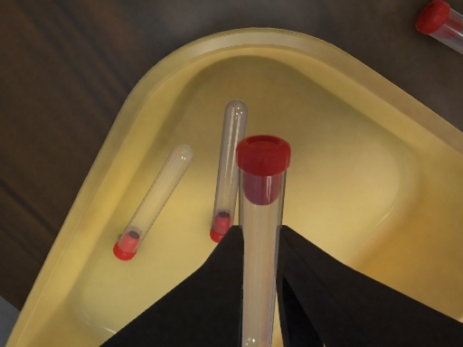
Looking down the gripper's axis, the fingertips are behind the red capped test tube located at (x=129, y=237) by 0.07 m.
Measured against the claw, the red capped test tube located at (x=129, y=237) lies left.
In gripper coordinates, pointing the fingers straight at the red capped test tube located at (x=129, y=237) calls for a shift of 0.07 m left and 0.05 m down.
